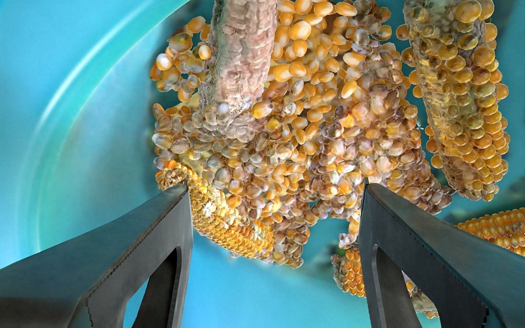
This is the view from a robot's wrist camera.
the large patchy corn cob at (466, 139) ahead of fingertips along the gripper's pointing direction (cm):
12.0
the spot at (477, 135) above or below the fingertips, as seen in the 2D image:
above
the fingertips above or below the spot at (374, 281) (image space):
above
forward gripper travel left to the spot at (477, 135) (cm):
11.7
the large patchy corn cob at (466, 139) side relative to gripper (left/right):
right
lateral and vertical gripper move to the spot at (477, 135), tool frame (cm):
right by 10.4 / down by 3.9
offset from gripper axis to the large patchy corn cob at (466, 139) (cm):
right by 10.1 / down by 4.3
